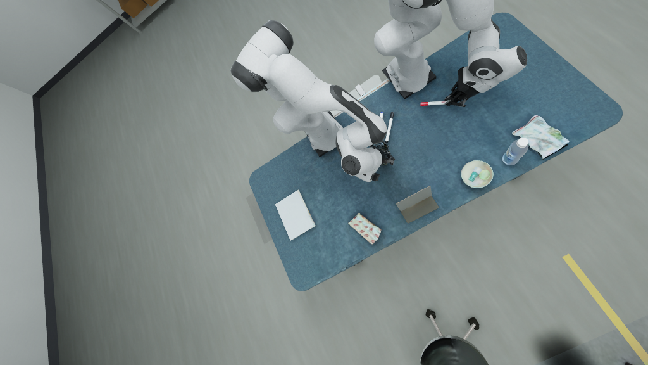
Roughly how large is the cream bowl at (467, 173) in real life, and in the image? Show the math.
True size ≈ 11.2 cm
Opposite edges: (477, 160), (477, 188)
Apparent size = 188 - 160 = 28 px
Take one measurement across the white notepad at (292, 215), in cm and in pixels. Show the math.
True size ≈ 14.7 cm
Opposite edges: (282, 221), (307, 209)
Apparent size = sqrt((307 - 282)^2 + (221 - 209)^2) = 28 px
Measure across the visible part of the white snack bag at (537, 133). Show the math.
True size ≈ 15.6 cm
Opposite edges: (526, 124), (558, 150)
Apparent size = sqrt((558 - 526)^2 + (150 - 124)^2) = 41 px
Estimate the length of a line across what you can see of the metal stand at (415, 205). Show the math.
True size ≈ 14.7 cm
Opposite edges: (401, 213), (432, 197)
Apparent size = sqrt((432 - 401)^2 + (213 - 197)^2) = 35 px
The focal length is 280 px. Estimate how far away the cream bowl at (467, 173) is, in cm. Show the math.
Distance = focal length * true size / apparent size = 280 * 11.2 / 28 = 112.0 cm
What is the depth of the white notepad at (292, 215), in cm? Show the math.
Distance = focal length * true size / apparent size = 280 * 14.7 / 28 = 147.0 cm
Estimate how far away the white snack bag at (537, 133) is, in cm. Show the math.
Distance = focal length * true size / apparent size = 280 * 15.6 / 41 = 106.5 cm
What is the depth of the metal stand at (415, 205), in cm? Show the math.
Distance = focal length * true size / apparent size = 280 * 14.7 / 35 = 117.6 cm
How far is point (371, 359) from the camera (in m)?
1.822
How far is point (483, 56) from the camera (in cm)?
94.5
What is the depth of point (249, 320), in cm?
218.3
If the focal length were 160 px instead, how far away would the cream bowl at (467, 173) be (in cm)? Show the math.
Distance = focal length * true size / apparent size = 160 * 11.2 / 28 = 64.0 cm
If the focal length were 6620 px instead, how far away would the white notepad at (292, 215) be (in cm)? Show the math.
Distance = focal length * true size / apparent size = 6620 * 14.7 / 28 = 3475.5 cm
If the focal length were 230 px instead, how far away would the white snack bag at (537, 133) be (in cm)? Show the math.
Distance = focal length * true size / apparent size = 230 * 15.6 / 41 = 87.5 cm
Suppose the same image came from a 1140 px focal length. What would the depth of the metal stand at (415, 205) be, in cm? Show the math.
Distance = focal length * true size / apparent size = 1140 * 14.7 / 35 = 478.8 cm
